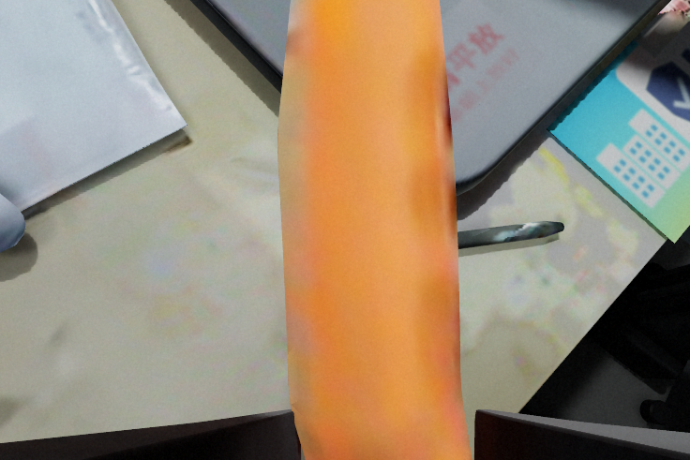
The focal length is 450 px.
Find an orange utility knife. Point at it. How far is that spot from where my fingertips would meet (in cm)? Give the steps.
Where the fingertips would meet: pixel (387, 444), depth ≈ 8.8 cm
Orange utility knife: pixel (343, 44), depth ≈ 7.6 cm
Forward = object depth − fingertip depth = 7.6 − 8.8 = -1.2 cm
Right of the fingertips ≈ -0.7 cm
Down from the fingertips ≈ -7.2 cm
Total distance = √(forward² + right² + down²) = √((-1.2)² + (-0.7)² + (-7.2)²) = 7.3 cm
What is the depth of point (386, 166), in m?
0.078
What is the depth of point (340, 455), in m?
0.078
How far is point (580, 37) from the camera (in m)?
0.256
